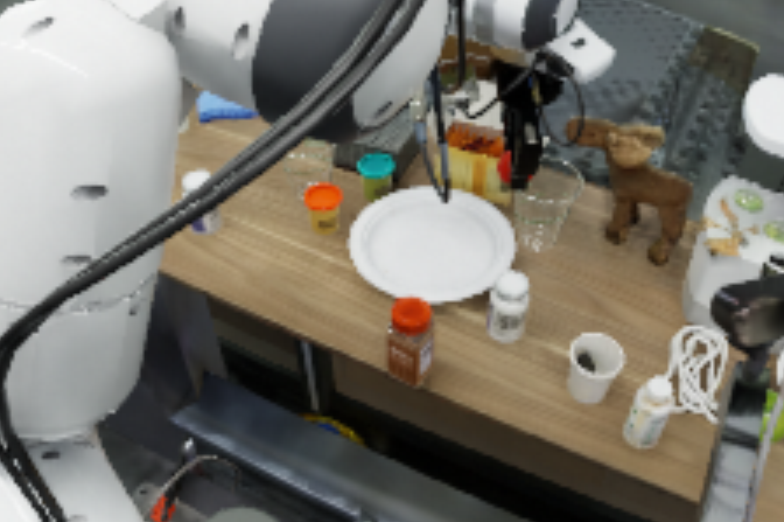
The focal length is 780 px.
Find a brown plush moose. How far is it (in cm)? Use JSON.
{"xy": [621, 152], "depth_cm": 97.1}
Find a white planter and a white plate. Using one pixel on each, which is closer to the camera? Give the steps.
White planter: pixel (761, 253), depth ≈ 88.3 cm
White plate: pixel (456, 264), depth ≈ 102.3 cm
Depths: 88.3 < 102.3
Answer: white planter
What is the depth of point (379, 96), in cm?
29.9
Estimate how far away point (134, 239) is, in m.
0.232
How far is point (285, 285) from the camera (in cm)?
97.8
